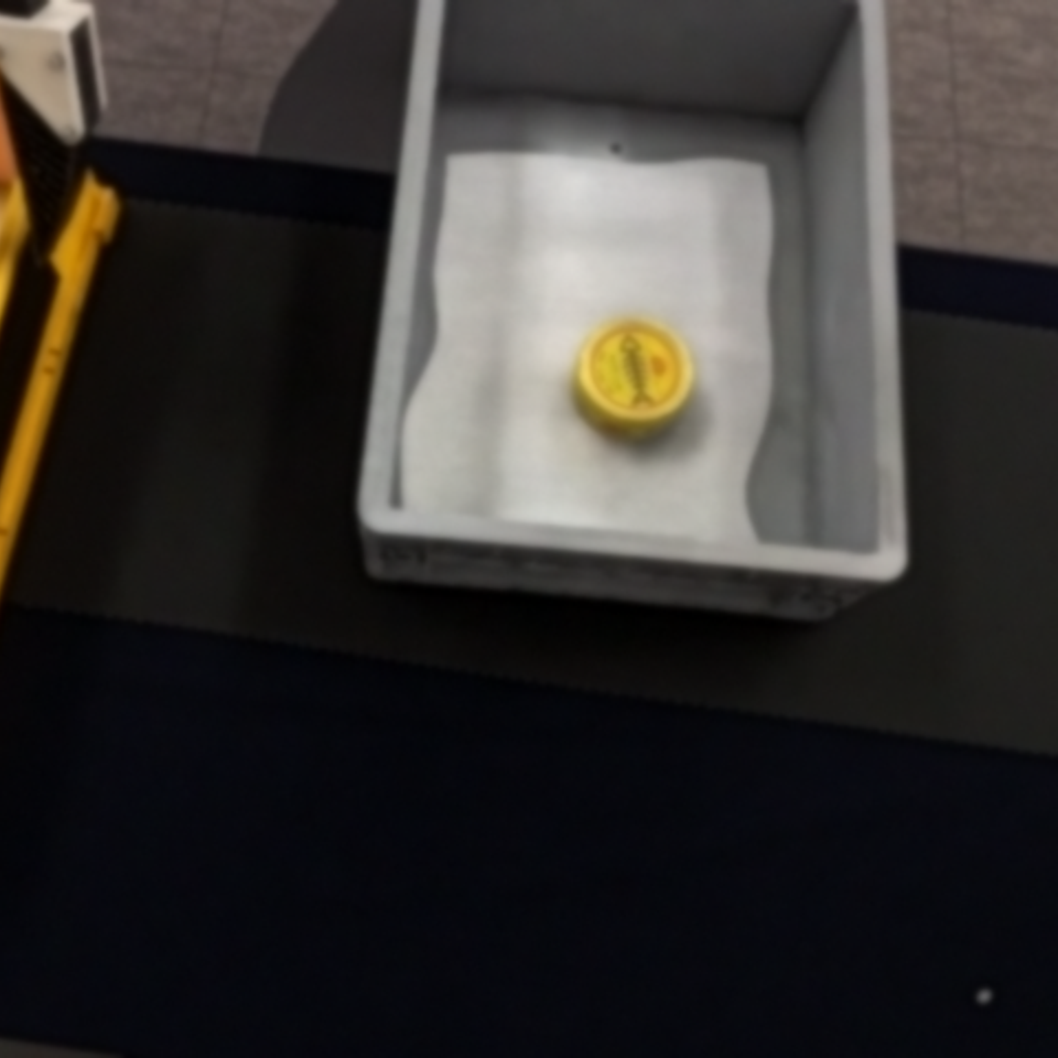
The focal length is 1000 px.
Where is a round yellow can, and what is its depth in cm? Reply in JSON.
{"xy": [609, 375], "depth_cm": 64.4}
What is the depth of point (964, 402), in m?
0.685
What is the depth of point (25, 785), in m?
0.605
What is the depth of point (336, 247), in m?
0.711
